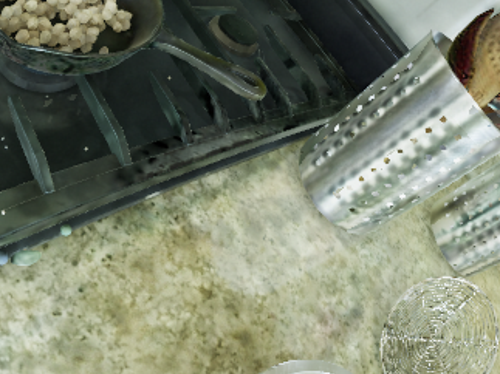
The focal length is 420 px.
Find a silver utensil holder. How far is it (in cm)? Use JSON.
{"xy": [338, 181], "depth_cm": 36.7}
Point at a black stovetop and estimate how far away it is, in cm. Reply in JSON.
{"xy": [107, 173], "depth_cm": 24.9}
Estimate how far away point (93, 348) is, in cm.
21.4
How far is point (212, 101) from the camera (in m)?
0.332
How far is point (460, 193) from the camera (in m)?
0.500
